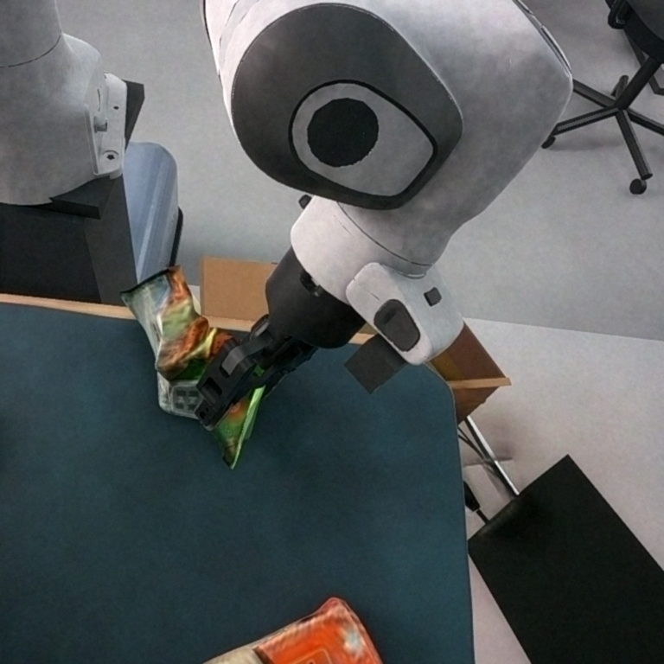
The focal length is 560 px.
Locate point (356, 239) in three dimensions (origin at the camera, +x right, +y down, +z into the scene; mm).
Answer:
(14, -54, 325)

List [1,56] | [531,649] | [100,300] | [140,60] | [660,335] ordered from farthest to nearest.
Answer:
[140,60], [660,335], [531,649], [100,300], [1,56]

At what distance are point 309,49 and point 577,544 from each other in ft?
4.364

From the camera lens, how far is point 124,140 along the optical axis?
0.626 m

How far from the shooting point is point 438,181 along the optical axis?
29.6cm

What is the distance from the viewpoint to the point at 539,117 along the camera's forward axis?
0.926 feet

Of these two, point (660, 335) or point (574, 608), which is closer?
point (574, 608)

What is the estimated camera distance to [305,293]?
36.1 cm

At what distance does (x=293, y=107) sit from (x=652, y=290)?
73.87 inches

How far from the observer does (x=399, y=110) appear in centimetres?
24.5

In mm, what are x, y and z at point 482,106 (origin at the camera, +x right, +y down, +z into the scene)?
(73, -109, 272)

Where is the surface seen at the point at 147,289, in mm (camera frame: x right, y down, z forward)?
(-160, -37, 485)

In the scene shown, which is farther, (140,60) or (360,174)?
(140,60)

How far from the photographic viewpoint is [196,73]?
187.1cm

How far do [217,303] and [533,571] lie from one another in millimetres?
889

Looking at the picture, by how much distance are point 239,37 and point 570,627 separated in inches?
51.52

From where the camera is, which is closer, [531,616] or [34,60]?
[34,60]

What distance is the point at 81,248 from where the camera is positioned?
608 mm

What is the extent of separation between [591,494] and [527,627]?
0.364 meters

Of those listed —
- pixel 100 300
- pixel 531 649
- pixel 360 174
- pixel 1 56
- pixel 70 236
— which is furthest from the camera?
pixel 531 649

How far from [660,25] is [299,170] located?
196.1cm

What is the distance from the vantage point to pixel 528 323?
5.291 ft

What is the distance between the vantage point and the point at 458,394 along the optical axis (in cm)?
103.9
